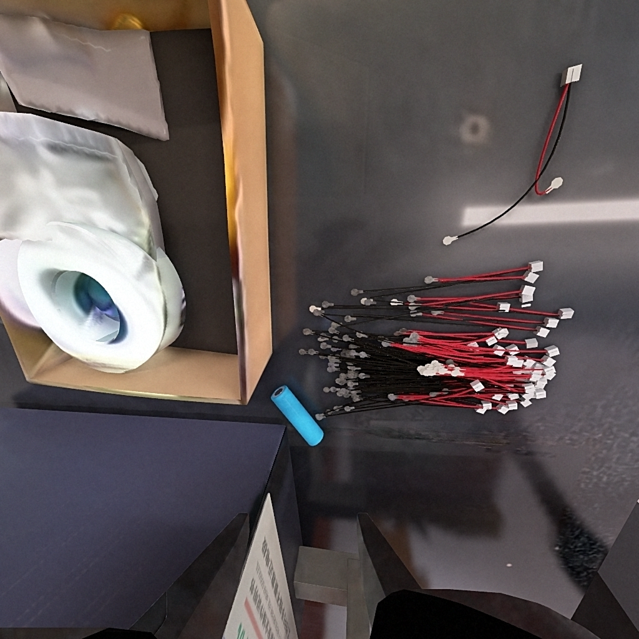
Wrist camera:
1. Out of the flat plastic bag at [42, 60] and the white roll, which one is the farther away? Tell me briefly.
The white roll is further away.
2. From this photo, how wide is the white roll? Tell me briefly.
Close to 0.077 m.
3. Find the distance between the translucent plastic bag at [121, 194] and the camera. Tell me briefly.
It's 0.109 m away.
